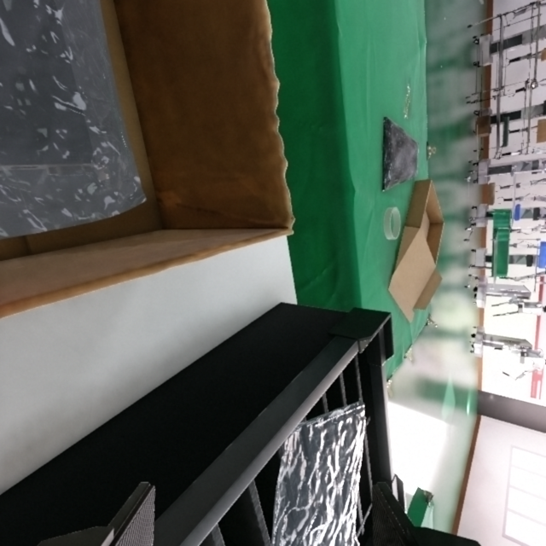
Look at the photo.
Relative to the gripper's fingertips, the spot at pixel x=212, y=57 is positioned 0.04 m left, 0.23 m up and 0.08 m forward.
The fingertips would draw level with the spot at pixel x=274, y=166 after a forward move of 0.07 m.
The spot at pixel x=199, y=453 lies ahead of the gripper tips, along the gripper axis, by 0.12 m.
The up/down move of the end effector in its own frame that lines it up with the spot at pixel x=274, y=166 is 0.16 m up.
To grasp the spot at pixel x=199, y=453, the jaws have to slide left.
